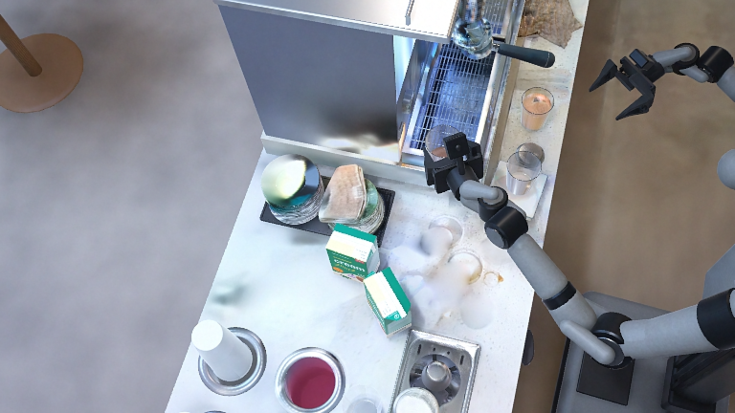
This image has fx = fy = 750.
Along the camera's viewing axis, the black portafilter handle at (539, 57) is 1.59 m out.
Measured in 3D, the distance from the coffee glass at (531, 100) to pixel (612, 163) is 1.09 m.
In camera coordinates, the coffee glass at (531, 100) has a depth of 1.80 m.
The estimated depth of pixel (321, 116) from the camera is 1.60 m.
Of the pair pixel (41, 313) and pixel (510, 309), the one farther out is pixel (41, 313).
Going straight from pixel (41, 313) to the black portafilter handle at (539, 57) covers 1.98 m.
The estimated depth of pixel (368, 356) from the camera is 1.63 m.
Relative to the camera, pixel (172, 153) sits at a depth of 2.89 m.
